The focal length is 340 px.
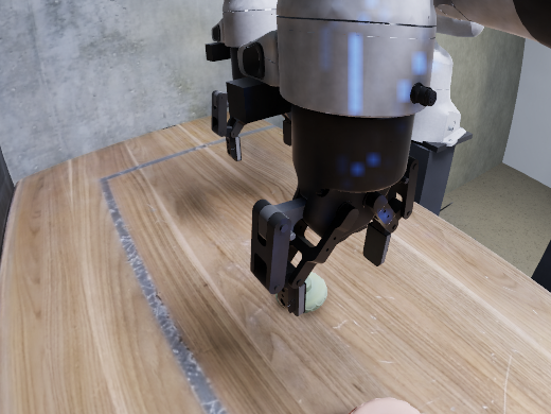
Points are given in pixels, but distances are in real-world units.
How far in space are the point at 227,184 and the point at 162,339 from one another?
14.42 inches

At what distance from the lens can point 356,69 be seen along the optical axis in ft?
0.473

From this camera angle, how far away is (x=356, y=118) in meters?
0.164

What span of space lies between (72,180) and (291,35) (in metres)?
0.777

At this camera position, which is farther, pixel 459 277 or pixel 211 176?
pixel 211 176

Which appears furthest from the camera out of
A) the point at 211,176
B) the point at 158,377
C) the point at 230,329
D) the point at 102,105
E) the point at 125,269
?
the point at 102,105

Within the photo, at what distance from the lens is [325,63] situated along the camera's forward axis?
147 mm

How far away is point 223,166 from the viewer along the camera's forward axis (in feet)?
2.442

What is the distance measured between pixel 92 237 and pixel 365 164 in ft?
1.738

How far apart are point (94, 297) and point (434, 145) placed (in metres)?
0.795

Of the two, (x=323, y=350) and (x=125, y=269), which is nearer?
(x=323, y=350)

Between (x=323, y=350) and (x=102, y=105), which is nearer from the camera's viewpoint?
(x=323, y=350)

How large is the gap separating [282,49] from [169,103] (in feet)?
2.950

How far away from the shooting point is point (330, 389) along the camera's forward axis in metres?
0.316

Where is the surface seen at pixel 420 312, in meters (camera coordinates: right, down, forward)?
(0.183, 0.131, 0.391)

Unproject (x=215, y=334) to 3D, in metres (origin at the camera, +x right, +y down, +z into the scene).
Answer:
(-0.070, 0.150, 0.380)

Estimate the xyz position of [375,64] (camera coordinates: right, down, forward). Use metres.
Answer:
(0.045, -0.065, 0.141)

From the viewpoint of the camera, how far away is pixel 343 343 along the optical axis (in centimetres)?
36.3

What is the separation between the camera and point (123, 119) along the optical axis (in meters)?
0.914

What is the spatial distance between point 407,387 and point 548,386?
187 millimetres

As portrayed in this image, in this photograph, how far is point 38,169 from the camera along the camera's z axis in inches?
32.42

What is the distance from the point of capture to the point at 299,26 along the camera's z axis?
14.6 cm

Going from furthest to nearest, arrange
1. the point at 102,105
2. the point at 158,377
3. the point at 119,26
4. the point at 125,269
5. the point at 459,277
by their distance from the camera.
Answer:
the point at 102,105 > the point at 119,26 > the point at 125,269 > the point at 459,277 > the point at 158,377
